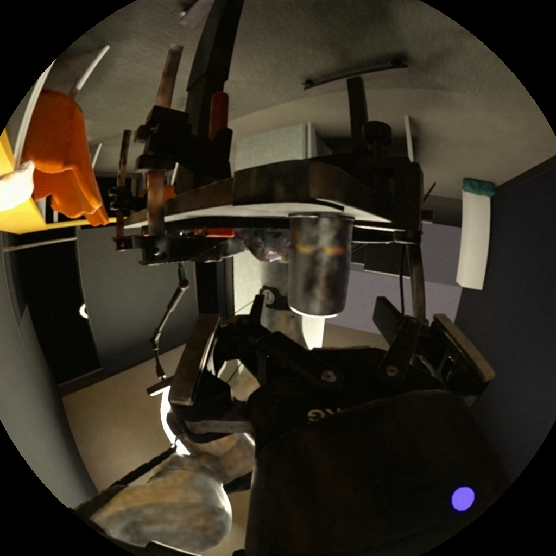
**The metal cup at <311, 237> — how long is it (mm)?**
82

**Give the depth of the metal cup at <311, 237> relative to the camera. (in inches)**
6.2

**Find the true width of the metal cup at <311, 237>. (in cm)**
5.1

